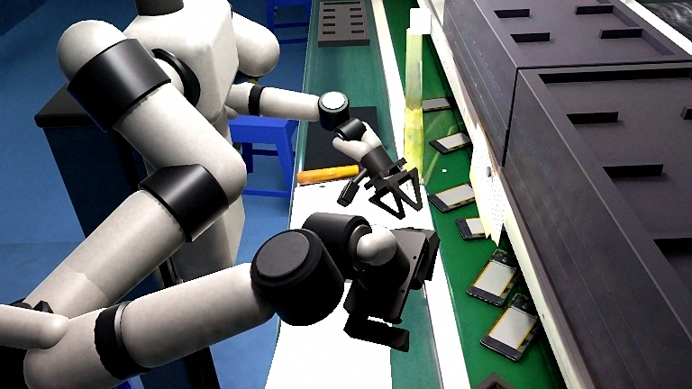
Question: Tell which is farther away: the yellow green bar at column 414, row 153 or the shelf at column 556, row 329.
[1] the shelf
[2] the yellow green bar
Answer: [2]

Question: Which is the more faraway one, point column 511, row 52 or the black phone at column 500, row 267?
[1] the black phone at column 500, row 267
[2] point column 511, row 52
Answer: [1]

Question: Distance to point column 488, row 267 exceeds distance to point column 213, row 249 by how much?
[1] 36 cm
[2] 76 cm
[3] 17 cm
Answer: [1]

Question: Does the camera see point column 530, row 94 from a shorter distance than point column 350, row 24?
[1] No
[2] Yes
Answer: [2]

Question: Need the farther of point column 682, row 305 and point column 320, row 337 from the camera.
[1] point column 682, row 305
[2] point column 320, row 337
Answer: [2]

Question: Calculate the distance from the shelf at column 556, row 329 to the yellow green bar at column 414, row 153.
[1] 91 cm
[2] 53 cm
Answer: [1]

